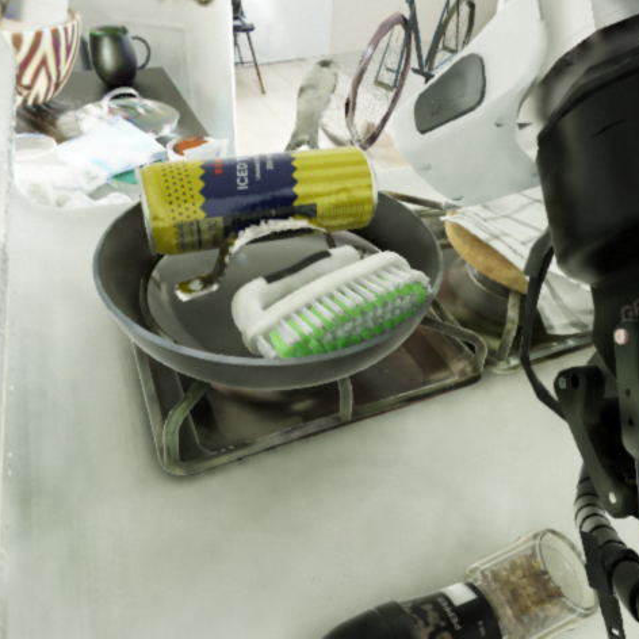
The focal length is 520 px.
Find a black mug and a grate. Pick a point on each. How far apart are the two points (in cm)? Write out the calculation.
Black mug: at (107, 43), depth ≈ 113.5 cm
Grate: at (169, 440), depth ≈ 26.9 cm
Gap in the image plane ≈ 78.9 cm
Depth gap = 113.5 − 26.9 = 86.6 cm
Distance = √(gap in the image plane² + depth gap²) = √(78.9² + 86.6²) = 117.2 cm
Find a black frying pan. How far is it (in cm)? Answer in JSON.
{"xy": [123, 241], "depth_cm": 32.6}
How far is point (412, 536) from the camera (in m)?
0.265
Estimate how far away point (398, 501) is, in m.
0.279
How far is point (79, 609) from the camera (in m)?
0.225
